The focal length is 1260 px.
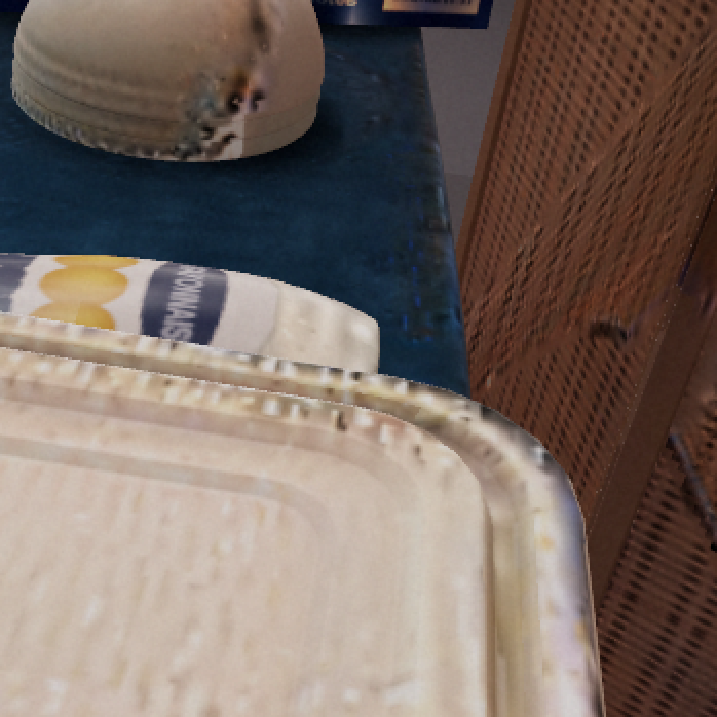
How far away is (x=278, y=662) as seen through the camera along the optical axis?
0.496ft

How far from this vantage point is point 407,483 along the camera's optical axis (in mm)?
180

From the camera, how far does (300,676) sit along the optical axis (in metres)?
0.149

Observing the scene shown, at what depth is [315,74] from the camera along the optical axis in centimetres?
45.0

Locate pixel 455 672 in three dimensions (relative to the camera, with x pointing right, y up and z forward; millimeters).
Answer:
(11, -37, 148)

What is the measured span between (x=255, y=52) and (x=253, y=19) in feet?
0.035

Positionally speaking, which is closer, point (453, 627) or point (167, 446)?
point (453, 627)

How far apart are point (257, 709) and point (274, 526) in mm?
34

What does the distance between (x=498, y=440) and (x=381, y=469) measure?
22 mm

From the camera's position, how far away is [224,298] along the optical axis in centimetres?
26.0

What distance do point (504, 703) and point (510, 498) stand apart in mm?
41

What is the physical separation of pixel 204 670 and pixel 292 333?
115 millimetres

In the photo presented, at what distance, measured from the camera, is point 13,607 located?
15.3 cm

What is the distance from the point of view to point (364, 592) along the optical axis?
0.529 feet

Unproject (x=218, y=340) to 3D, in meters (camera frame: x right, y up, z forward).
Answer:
(-0.028, 0.004, 0.250)

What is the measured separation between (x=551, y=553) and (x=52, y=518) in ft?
0.224

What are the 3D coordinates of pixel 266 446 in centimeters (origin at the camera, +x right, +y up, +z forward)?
(-1.4, -1.3, 18.6)

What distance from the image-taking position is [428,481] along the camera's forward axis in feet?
0.589

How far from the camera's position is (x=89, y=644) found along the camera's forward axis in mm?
150
